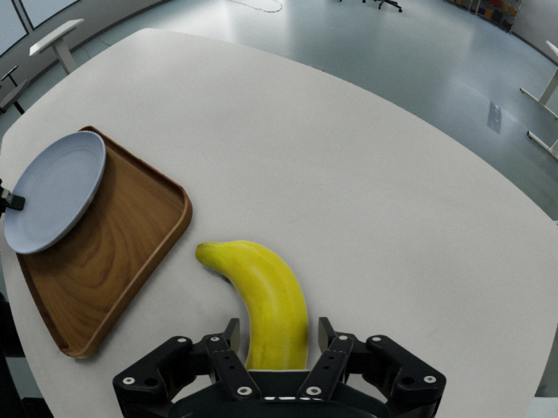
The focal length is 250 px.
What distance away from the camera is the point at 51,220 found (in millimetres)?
231

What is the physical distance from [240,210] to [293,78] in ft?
0.803

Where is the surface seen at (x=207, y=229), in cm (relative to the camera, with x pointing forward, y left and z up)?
(23.7, 6.9, -2.0)

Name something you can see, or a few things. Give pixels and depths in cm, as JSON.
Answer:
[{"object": "yellow banana", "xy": [265, 280], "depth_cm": 17.5}, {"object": "light blue plate", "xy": [79, 172], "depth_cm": 27.2}]

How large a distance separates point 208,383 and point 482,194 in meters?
0.355

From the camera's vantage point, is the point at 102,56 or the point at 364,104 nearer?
the point at 364,104

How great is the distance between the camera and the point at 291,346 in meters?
0.152

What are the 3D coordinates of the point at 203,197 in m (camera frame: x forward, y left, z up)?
(0.256, 0.079, 0.012)

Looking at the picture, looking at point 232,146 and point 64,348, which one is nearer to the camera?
point 64,348

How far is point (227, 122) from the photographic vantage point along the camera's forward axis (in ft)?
1.029

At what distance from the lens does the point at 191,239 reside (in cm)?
23.2

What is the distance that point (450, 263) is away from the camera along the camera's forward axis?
0.673 feet

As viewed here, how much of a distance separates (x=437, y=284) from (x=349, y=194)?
125mm

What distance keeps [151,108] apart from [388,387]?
0.439 m

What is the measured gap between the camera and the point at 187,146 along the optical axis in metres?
0.295

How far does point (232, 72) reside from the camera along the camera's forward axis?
0.381m

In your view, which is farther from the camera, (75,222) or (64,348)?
(75,222)

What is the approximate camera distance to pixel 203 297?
204 millimetres
